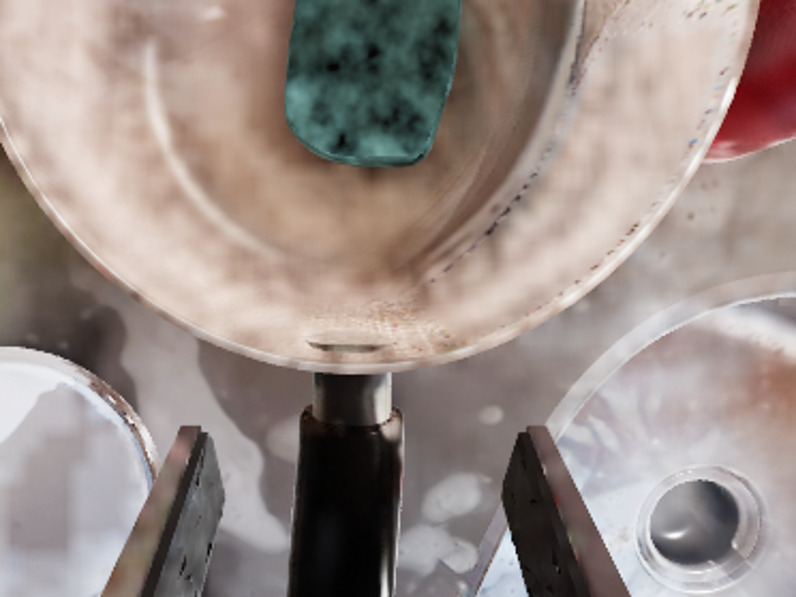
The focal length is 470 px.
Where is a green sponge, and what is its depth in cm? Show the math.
Pixel: (381, 88)
Edge pixels: (291, 32), (457, 56)
Span in pixels = √((457 - 291)² + (56 - 32)²) = 168 px
Physical span ≈ 5.4 cm
Distance from the camera = focal length × physical span / span in pixels = 470 × 5.4 / 168 = 15.1 cm
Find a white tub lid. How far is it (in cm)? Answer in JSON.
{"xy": [9, 550], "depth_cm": 19.8}
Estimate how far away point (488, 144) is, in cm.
18.0
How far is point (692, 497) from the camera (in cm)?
38.8
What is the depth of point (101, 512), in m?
0.196
